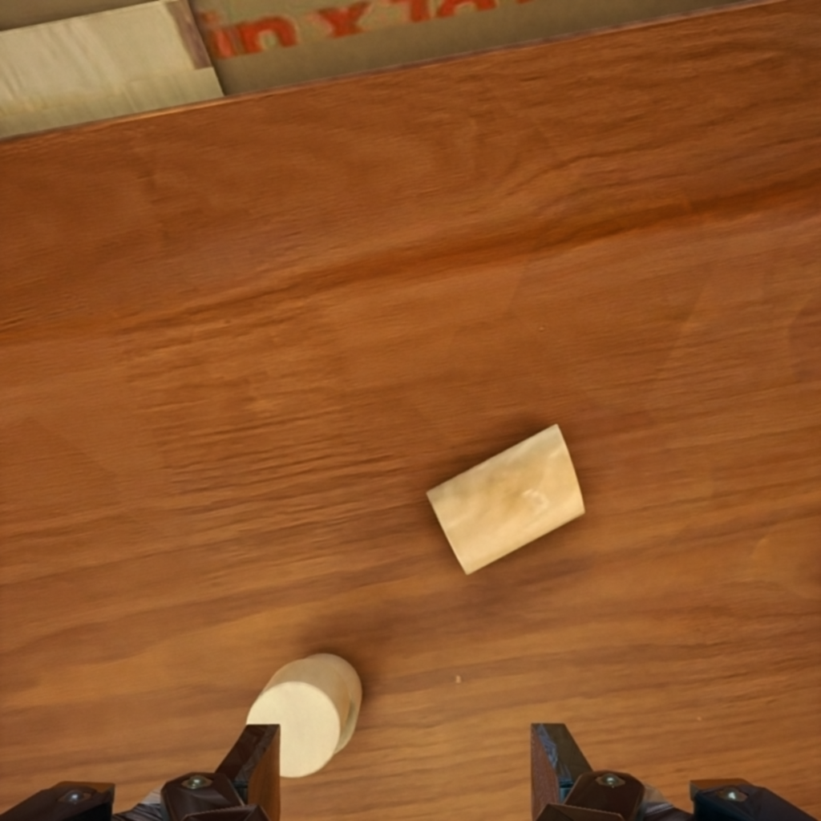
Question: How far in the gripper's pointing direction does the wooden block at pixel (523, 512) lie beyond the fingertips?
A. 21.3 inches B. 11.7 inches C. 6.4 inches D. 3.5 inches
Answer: D.

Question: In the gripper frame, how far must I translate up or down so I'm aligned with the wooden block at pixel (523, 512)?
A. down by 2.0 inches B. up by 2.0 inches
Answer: B.

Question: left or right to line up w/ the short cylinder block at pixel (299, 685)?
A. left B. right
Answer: A.

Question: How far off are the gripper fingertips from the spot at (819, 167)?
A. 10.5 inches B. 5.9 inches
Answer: A.

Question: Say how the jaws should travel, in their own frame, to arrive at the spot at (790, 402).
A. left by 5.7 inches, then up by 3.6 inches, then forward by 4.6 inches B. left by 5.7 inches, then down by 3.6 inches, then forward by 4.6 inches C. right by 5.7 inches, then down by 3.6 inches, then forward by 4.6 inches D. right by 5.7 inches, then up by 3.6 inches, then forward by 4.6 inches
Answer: D.

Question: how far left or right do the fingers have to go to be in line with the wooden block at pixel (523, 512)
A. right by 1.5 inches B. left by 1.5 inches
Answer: A.

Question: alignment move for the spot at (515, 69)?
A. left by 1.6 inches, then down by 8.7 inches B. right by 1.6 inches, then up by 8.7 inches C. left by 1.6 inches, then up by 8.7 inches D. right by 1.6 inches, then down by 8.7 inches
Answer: B.

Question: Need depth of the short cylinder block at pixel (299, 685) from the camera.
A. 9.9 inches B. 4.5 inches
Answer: A.

